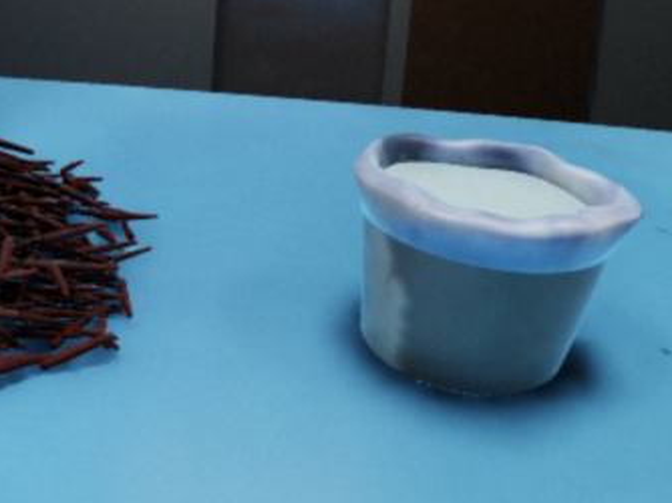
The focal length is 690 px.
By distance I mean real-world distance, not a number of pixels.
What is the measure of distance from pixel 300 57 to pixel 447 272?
0.482 metres

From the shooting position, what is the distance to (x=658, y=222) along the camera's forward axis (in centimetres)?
23.4

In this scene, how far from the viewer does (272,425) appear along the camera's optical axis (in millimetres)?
113

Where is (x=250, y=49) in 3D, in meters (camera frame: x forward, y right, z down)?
(0.559, -0.070, -0.169)

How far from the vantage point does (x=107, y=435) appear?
103 mm

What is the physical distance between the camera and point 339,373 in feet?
0.429

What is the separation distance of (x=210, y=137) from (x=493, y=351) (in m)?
0.186

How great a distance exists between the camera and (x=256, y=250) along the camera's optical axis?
0.178m

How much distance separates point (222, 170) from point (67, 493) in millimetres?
161

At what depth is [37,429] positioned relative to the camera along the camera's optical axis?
0.101 m

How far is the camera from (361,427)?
0.381ft

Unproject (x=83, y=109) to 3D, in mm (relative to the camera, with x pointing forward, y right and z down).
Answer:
(297, -116, -64)

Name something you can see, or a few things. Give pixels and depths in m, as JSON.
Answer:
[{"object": "cup", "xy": [475, 296], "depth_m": 0.115}]

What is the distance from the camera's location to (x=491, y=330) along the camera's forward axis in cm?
11.8

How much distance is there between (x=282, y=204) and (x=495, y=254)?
0.368 ft
